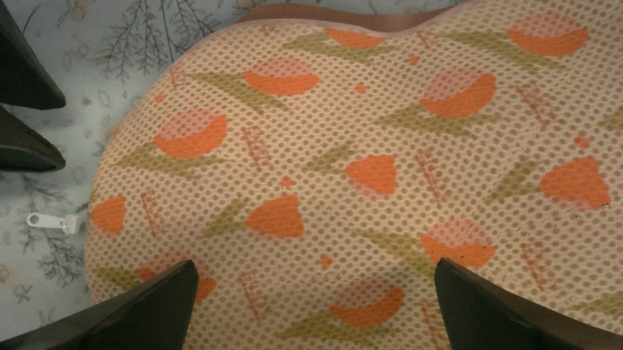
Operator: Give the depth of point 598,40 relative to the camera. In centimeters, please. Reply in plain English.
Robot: The range from the camera to point 598,40 is 17.4 cm.
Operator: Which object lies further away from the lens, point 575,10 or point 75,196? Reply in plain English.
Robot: Of point 575,10 and point 75,196, the camera is farther from point 75,196.
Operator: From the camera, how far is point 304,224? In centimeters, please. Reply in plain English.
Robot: Point 304,224 is at a depth of 16.8 cm.
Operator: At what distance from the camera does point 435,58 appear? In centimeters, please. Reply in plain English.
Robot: The camera sees point 435,58 at a depth of 18.2 cm.
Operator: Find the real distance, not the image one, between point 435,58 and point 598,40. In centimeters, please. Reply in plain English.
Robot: The distance of point 435,58 from point 598,40 is about 7.0 cm.
